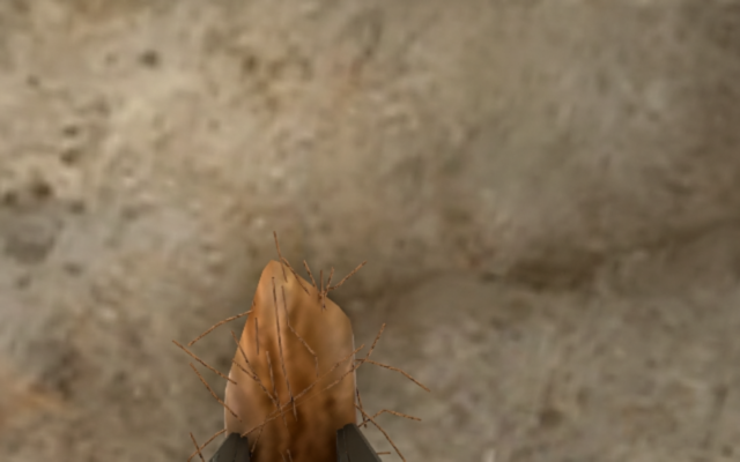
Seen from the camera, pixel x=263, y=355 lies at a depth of 5 inches.
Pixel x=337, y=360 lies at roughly 5 inches from the camera.
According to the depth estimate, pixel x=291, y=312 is 5 inches from the camera.
